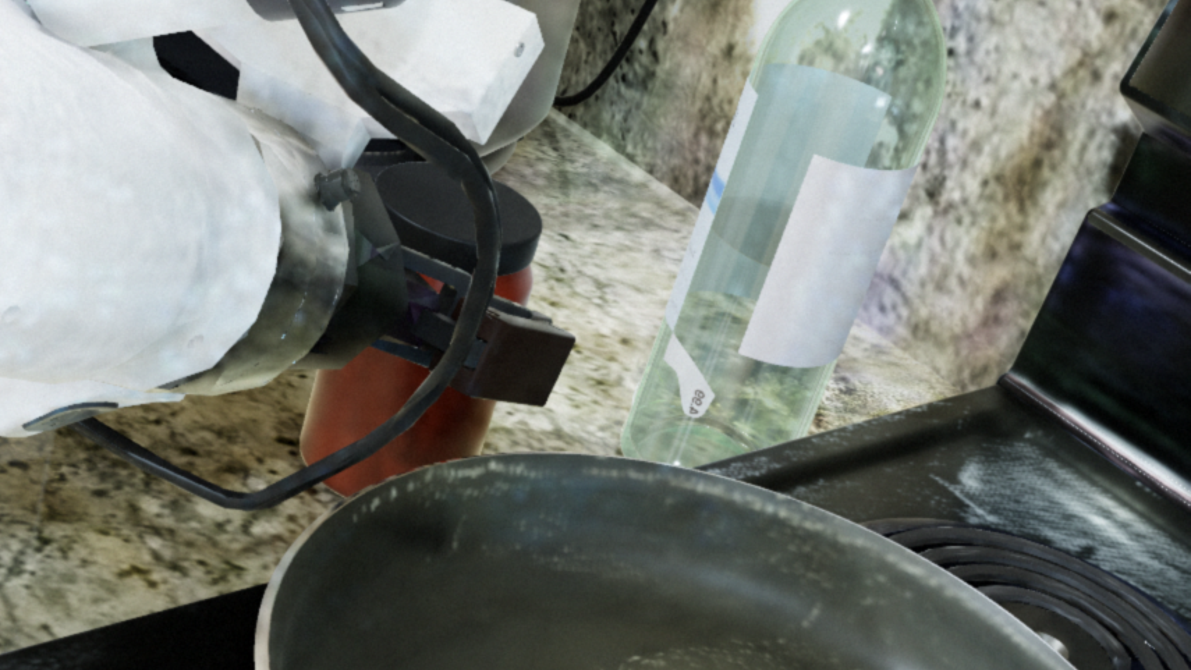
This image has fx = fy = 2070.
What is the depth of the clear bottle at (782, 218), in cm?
82.8
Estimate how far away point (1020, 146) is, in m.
0.999
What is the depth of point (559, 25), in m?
1.063
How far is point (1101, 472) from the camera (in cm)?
88.8
